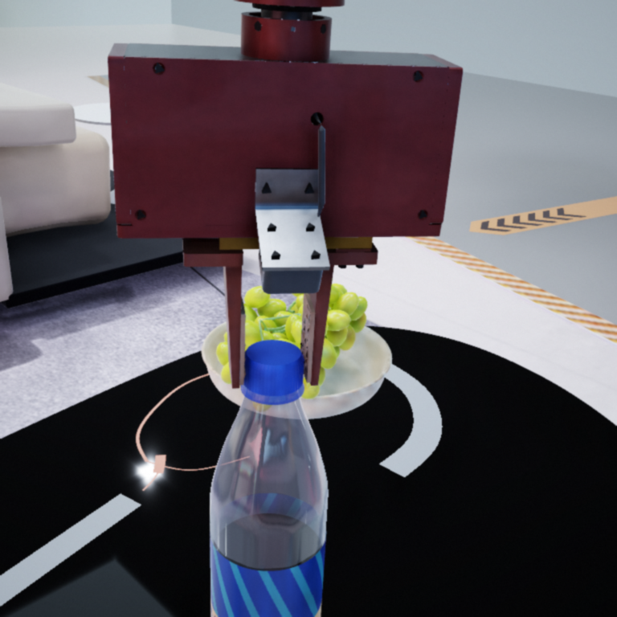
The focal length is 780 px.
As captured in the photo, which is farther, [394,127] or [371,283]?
[371,283]

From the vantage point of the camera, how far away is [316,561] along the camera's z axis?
41.8 centimetres

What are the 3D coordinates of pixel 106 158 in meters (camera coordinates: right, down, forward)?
(-0.506, -0.375, 1.962)

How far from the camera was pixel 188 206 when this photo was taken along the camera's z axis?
326 millimetres

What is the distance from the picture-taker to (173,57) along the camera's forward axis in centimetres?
30.2

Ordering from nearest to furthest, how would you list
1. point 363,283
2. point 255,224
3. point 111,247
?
point 255,224 < point 111,247 < point 363,283

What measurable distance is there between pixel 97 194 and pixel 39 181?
16.6 cm

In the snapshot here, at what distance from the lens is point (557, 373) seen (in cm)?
169.2

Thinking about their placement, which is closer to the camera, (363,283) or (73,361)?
(73,361)

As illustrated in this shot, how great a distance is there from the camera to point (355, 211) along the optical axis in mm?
339

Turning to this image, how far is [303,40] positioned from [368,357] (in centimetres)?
57.7

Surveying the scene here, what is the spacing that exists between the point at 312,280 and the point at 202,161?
0.216 feet

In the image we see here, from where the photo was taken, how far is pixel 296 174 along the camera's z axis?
32.5 cm

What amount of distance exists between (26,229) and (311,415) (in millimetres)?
1355

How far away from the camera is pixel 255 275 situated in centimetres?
209.9

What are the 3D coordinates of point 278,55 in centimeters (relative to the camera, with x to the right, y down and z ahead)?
(-1.2, -10.0, 30.9)

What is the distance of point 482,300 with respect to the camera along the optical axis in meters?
2.038

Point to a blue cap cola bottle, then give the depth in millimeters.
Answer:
(273, 477), 386 millimeters
